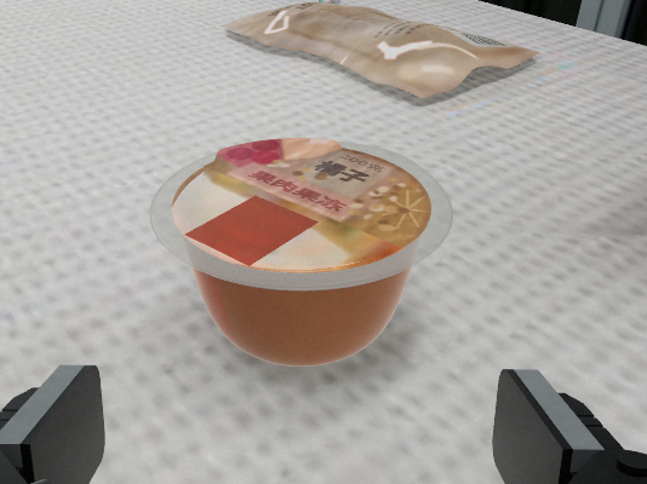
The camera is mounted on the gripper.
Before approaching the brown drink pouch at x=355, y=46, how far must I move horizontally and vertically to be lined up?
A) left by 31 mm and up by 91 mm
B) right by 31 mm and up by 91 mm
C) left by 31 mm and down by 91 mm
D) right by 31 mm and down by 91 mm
B
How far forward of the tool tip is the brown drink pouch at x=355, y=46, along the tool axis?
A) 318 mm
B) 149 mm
A
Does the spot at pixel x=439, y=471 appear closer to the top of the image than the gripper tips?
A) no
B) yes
A
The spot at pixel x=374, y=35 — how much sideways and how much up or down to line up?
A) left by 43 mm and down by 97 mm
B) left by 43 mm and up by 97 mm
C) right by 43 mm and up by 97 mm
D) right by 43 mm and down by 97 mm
C
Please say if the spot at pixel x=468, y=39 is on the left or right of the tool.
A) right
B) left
A
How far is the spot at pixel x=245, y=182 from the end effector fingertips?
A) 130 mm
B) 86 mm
B
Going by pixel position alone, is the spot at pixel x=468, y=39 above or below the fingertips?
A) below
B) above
B
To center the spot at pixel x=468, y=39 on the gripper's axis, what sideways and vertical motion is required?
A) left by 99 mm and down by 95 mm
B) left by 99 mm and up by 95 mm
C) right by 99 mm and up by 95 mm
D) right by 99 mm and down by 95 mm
C
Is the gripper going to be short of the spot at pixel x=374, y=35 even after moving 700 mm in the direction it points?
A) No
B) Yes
A
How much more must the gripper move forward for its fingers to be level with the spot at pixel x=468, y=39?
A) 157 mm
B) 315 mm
B
